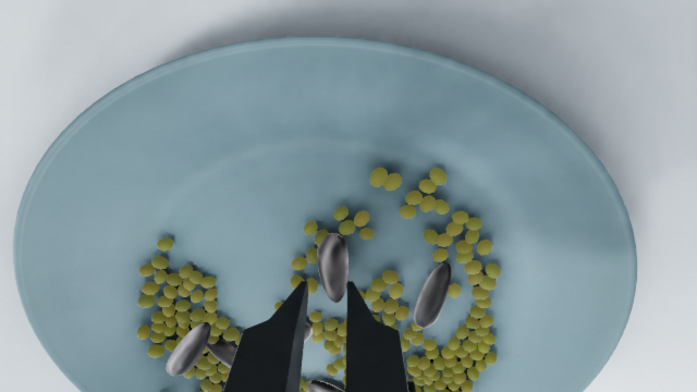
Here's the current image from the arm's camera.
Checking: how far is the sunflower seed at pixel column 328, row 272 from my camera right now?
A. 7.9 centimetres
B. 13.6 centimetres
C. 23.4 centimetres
B
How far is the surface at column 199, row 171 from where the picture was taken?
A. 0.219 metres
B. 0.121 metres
B
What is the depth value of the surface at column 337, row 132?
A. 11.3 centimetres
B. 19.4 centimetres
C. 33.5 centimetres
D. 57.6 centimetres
A
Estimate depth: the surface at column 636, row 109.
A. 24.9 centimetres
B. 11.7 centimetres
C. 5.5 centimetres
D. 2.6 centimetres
B
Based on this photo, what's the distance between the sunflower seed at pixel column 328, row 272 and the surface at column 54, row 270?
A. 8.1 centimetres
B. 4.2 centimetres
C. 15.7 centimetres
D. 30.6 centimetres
A
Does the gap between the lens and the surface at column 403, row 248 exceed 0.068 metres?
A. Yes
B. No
A
